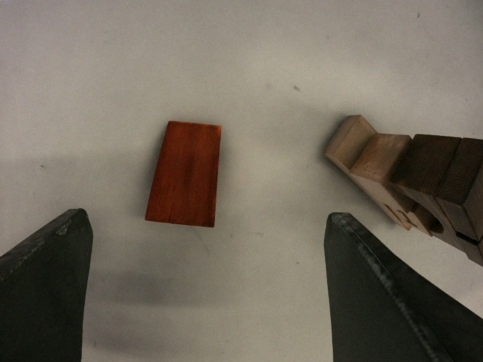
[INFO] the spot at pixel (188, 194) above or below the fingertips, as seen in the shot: Above
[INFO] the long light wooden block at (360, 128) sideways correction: Right 8.0cm
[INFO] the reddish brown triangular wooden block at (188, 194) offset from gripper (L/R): Left 1.1cm
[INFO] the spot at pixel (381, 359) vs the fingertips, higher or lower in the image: Lower
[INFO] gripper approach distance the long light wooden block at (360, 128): 6.8cm
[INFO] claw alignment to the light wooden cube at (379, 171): Right 7.9cm / up 1.4cm
